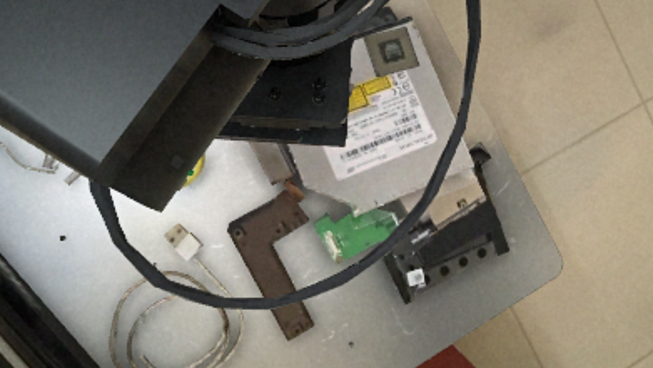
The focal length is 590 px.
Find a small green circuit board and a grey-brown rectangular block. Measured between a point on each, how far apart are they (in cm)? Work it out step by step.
Small green circuit board: at (336, 240), depth ≈ 44.8 cm
Grey-brown rectangular block: at (274, 164), depth ≈ 43.6 cm
Offset in the image plane ≈ 7.2 cm
Depth offset = 44.8 - 43.6 = 1.2 cm
Distance = √(offset in the image plane² + depth offset²) = √(7.2² + 1.2²) = 7.3 cm
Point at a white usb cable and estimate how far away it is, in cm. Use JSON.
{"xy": [111, 345], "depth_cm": 42.4}
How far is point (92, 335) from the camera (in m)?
0.432
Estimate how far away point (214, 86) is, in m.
0.159
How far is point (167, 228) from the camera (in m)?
0.442
